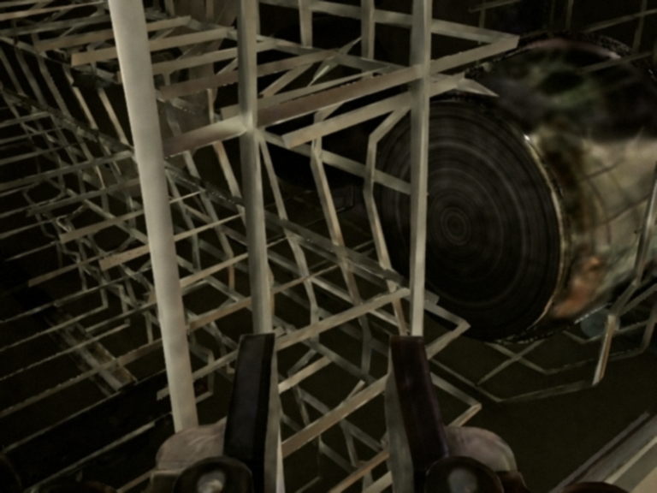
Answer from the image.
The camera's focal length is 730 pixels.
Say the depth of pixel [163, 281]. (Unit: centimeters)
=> 18.1
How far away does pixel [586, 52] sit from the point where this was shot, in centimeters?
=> 57.0
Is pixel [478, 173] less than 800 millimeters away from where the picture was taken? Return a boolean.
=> True
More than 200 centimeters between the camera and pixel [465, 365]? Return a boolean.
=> False
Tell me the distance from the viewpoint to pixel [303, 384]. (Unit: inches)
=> 25.2
